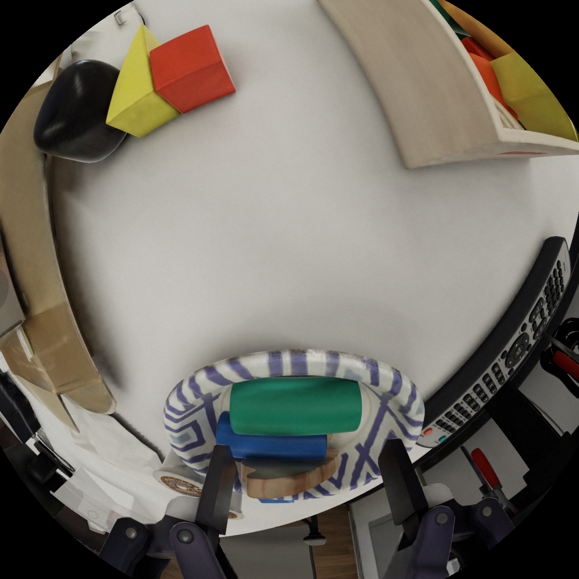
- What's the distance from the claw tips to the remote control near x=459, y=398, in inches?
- 4.3 inches
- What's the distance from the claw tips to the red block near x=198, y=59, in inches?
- 6.7 inches
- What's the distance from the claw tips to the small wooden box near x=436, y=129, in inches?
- 5.5 inches
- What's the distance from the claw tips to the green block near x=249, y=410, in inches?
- 1.3 inches
